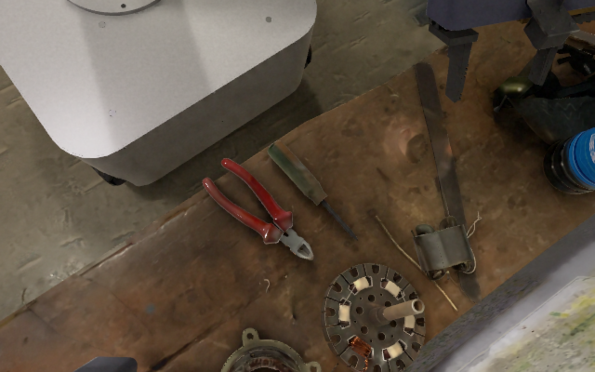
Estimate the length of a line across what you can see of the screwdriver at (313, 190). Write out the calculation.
Physical span ~ 16.6 cm
Opposite edges: (271, 144), (357, 239)
Apparent span = sqrt((357 - 271)**2 + (239 - 144)**2) = 128 px
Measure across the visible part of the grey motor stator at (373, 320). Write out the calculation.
Physical span ~ 12.6 cm
Opposite edges: (373, 263), (373, 369)
Apparent span = 369 - 263 = 106 px
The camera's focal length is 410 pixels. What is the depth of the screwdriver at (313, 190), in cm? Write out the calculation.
Distance = focal length * physical span / apparent span = 410 * 16.6 / 128 = 53.2 cm
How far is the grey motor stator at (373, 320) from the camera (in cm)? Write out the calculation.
Distance = focal length * physical span / apparent span = 410 * 12.6 / 106 = 48.7 cm
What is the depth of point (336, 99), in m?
1.083
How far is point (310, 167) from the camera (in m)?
0.554
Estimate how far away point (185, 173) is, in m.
1.014
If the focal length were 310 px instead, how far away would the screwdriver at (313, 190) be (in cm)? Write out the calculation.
Distance = focal length * physical span / apparent span = 310 * 16.6 / 128 = 40.2 cm
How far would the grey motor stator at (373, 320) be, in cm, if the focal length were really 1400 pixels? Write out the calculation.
Distance = focal length * physical span / apparent span = 1400 * 12.6 / 106 = 166.4 cm
